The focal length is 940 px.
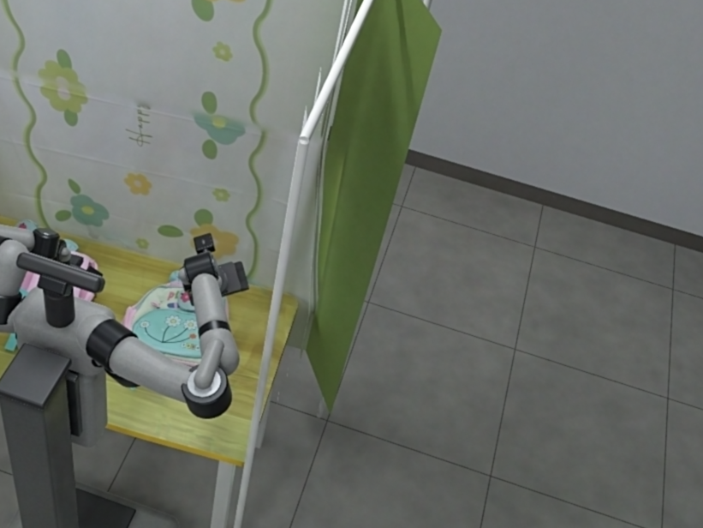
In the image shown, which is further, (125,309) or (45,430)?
(125,309)

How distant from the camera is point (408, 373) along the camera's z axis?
11.738 ft

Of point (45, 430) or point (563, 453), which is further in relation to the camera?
point (563, 453)

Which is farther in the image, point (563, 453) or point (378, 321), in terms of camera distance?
point (378, 321)

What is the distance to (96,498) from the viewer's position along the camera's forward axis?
278.1 cm

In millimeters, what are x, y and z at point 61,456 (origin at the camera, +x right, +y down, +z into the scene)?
(-639, 425, 2033)

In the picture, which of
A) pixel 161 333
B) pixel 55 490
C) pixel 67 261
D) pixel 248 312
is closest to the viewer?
pixel 55 490

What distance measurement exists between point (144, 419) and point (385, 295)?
1607 mm

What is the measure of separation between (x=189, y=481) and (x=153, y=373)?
4.859 ft

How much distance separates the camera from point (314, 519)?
3101 mm

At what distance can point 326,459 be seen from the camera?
10.705 ft

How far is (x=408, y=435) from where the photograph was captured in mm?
3387

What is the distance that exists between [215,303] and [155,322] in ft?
2.472

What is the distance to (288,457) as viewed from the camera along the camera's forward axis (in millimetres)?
3240

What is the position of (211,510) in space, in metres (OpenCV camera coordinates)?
(-0.459, 0.807, 3.054)

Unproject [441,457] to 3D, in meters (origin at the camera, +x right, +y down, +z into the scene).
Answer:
(0.315, 0.682, 3.352)

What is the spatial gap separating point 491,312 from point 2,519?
201.6 cm

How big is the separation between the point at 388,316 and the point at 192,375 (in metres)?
2.073

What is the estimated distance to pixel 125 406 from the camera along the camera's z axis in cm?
240.5

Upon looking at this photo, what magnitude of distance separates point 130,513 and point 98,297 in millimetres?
666

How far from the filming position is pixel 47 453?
193.8cm

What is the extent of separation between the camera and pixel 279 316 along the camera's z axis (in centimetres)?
269.7

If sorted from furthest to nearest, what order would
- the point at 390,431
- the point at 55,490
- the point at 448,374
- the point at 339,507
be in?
the point at 448,374 > the point at 390,431 > the point at 339,507 > the point at 55,490
